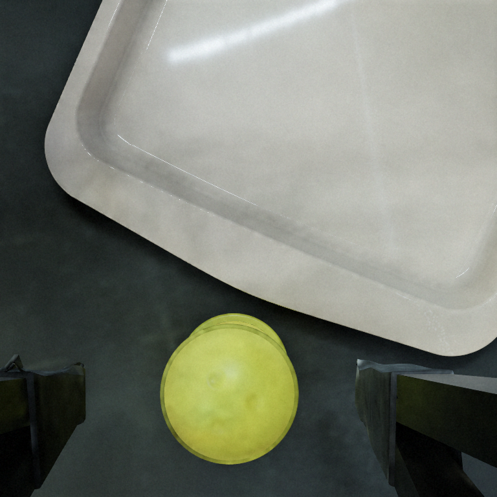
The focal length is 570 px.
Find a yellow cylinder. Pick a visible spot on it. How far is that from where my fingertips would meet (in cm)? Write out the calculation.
Where the fingertips would meet: at (221, 373), depth ≈ 14.2 cm
Yellow cylinder: at (231, 376), depth ≈ 12.8 cm
Forward = object depth − fingertip depth = 12.8 − 14.2 = -1.4 cm
Right of the fingertips ≈ 0.3 cm
Down from the fingertips ≈ -0.2 cm
Total distance = √(forward² + right² + down²) = √((-1.4)² + 0.3² + (-0.2)²) = 1.4 cm
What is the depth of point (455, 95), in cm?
18.0
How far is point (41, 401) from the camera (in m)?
0.115
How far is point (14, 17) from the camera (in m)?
0.184
